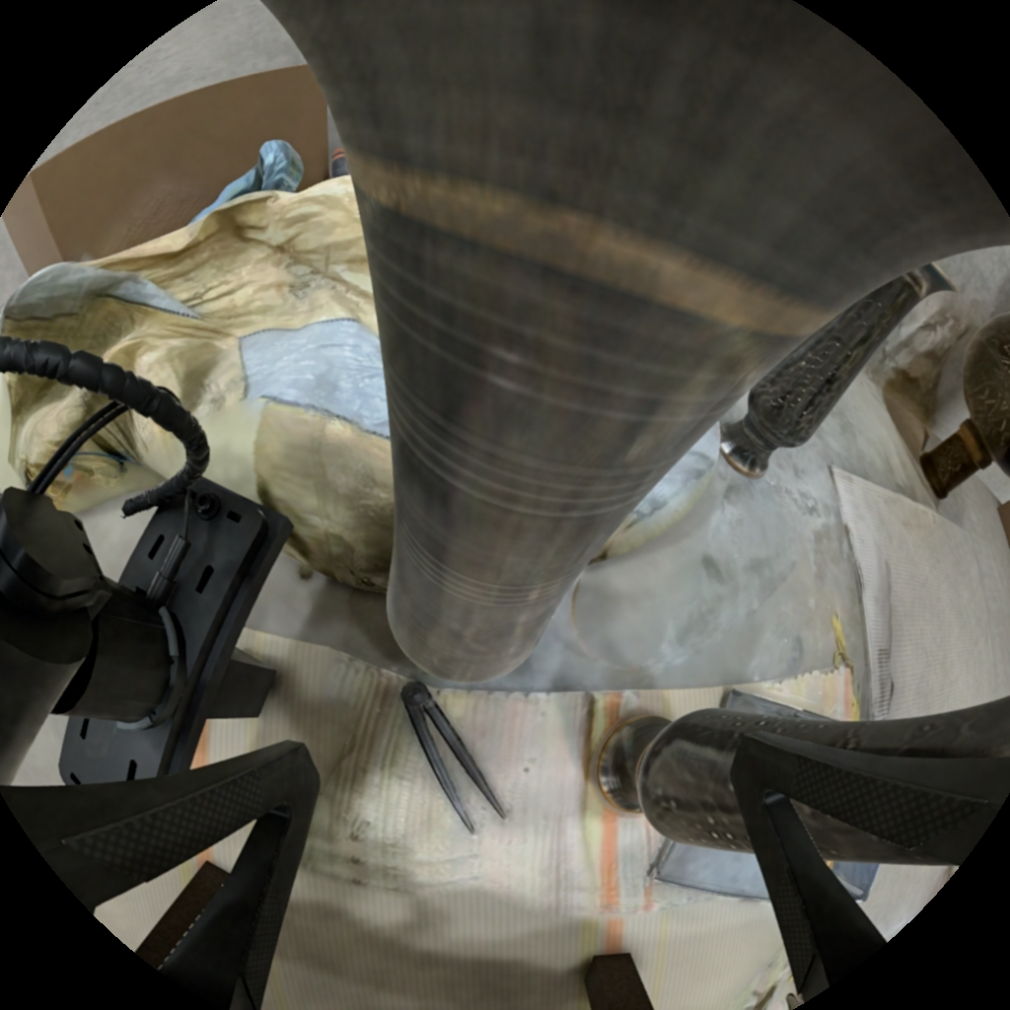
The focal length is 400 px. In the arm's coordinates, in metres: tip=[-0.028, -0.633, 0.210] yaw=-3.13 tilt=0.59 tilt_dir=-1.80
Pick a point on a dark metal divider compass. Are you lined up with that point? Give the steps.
Dark metal divider compass: at (420, 700)
Where the gripper would land: (462, 721)
Gap right in the image ≈ -0.031 m
Gap up in the image ≈ 0.015 m
Image right, in the arm's axes = (cos(yaw), sin(yaw)) = (cos(-3.13), sin(-3.13)) = (-1.000, -0.012)
Image up, in the arm's axes = (-sin(yaw), cos(yaw)) = (0.012, -1.000)
Move = gap right × image right + gap up × image up = -0.031 × (-1.000, -0.012) + 0.015 × (0.012, -1.000) = (0.031, -0.015) m
Goal = tip + move = (-0.028, -0.633) + (0.031, -0.015) = (0.003, -0.648) m
Distance to move = √(0.031² + (-0.015)²) = 0.034 m
Lined up (within 0.02 m)? 0.034 ≥ 0.02, so no
